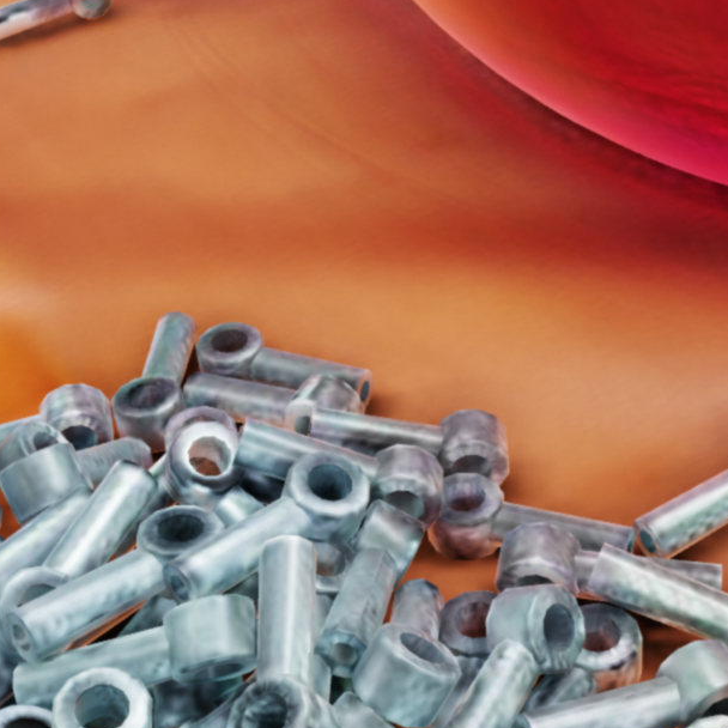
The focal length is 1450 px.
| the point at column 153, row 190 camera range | 27.4 cm |
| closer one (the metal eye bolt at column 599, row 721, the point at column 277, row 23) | the metal eye bolt at column 599, row 721 |
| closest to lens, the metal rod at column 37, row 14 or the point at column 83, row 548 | the point at column 83, row 548 |
